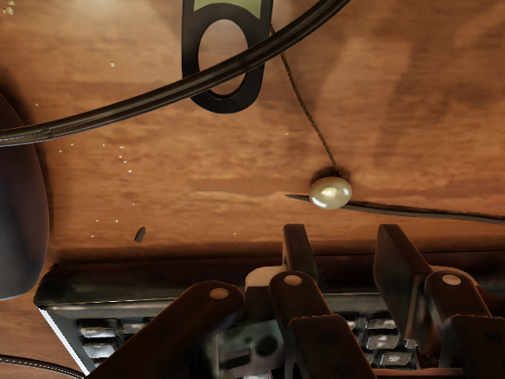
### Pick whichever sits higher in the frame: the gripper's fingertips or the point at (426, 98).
the point at (426, 98)

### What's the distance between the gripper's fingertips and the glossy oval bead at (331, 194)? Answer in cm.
2.9

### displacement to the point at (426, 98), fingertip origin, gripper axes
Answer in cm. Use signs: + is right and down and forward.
[3.3, -4.7, 2.3]

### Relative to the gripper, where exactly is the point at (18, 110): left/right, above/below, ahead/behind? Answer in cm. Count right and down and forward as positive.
[-11.1, -4.4, 2.8]

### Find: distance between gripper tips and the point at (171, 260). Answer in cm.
9.3

